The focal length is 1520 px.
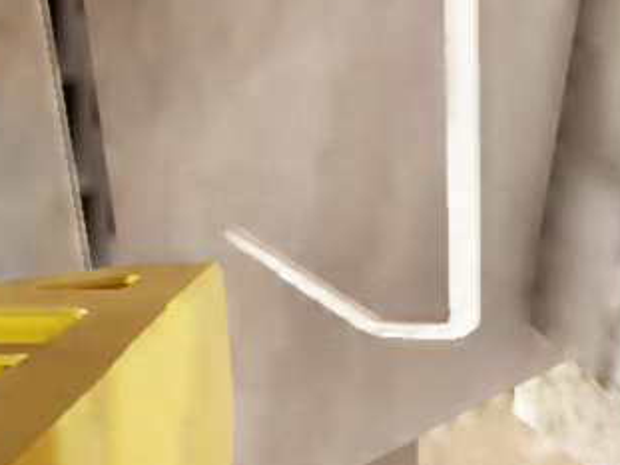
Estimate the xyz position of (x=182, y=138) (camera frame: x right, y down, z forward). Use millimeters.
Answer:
(-14, -10, 171)

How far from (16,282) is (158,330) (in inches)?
0.67

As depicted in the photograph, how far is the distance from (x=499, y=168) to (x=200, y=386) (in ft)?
0.381

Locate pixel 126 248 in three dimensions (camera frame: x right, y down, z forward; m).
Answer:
(-0.020, 0.002, 0.173)

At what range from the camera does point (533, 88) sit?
20.0 cm

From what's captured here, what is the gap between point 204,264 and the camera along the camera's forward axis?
0.322 feet

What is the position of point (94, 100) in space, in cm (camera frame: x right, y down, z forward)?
(-2.3, -1.4, 16.3)

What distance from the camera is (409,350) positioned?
20.8 centimetres

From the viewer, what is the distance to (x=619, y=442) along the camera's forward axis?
1.322 meters

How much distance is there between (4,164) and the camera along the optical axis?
137 mm

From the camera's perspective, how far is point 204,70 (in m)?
0.168

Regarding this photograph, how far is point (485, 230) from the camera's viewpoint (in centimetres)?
20.7

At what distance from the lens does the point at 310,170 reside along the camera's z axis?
0.184 m

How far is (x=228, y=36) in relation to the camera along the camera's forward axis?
0.552 feet

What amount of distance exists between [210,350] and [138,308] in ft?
0.054
